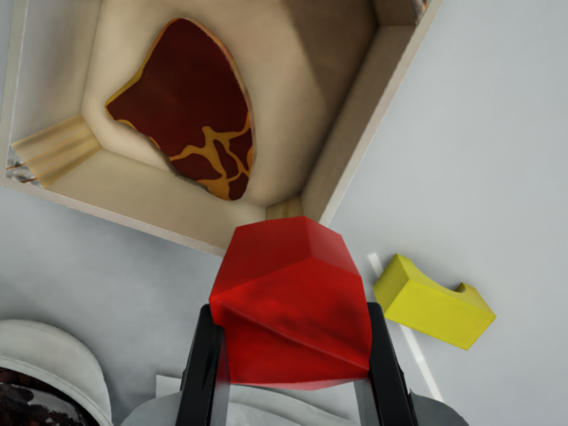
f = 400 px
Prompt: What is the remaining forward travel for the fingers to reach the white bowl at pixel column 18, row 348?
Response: 70 millimetres

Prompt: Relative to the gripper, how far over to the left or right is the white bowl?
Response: 155 millimetres left

